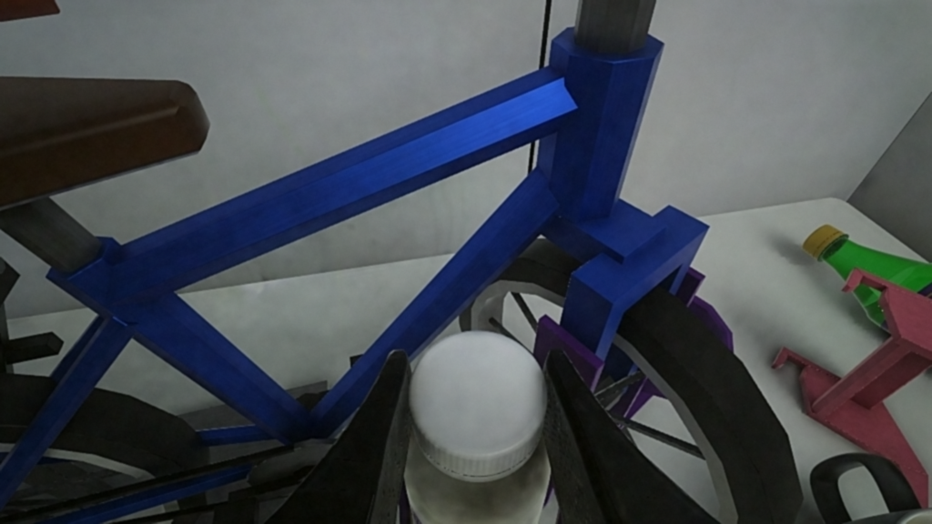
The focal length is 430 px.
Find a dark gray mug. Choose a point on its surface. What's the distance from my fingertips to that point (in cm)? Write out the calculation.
Where the fingertips would meet: pixel (477, 374), depth ≈ 13.3 cm
Dark gray mug: pixel (903, 497), depth ≈ 21.1 cm
Ahead = object depth - fingertip depth = 21.1 - 13.3 = 7.8 cm
Right of the fingertips ≈ 21.0 cm
Down from the fingertips ≈ 8.0 cm
Straight-line distance = sqrt(ahead^2 + right^2 + down^2) = sqrt(7.8^2 + 21.0^2 + 8.0^2) = 23.8 cm
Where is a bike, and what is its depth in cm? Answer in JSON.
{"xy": [105, 128], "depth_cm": 9.0}
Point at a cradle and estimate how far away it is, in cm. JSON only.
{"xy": [870, 423], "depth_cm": 30.4}
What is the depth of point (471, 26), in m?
0.294
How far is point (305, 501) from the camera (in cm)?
7.9
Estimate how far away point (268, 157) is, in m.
0.330
